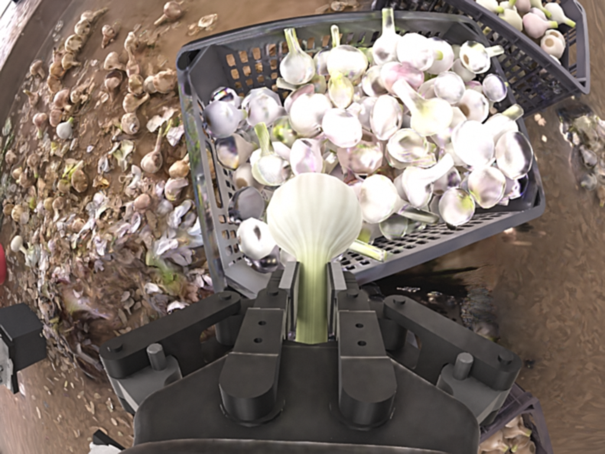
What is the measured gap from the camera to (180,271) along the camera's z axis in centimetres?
54.3

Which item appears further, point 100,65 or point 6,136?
point 6,136

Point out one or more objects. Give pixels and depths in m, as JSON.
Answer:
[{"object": "peeled garlic bulb", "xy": [319, 205], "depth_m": 0.153}]

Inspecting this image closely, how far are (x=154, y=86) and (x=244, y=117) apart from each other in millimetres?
372

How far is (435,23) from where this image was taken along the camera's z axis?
0.953 feet

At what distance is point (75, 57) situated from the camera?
577 mm

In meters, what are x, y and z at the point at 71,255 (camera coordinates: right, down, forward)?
(-0.544, 0.066, 0.521)

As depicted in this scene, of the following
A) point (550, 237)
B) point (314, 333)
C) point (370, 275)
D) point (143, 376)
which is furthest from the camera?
point (550, 237)

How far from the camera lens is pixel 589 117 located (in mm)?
488

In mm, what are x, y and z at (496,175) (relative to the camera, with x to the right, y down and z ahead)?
(215, -57, 265)

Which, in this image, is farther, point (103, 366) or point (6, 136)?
point (6, 136)

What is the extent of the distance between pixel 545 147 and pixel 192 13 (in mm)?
938

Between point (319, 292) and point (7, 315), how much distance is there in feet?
3.246

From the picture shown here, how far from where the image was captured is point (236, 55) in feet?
0.969

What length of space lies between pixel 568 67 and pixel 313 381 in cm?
70.9

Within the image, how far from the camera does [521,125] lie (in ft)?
0.944

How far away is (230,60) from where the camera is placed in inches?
20.65

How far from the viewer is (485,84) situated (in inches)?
11.16
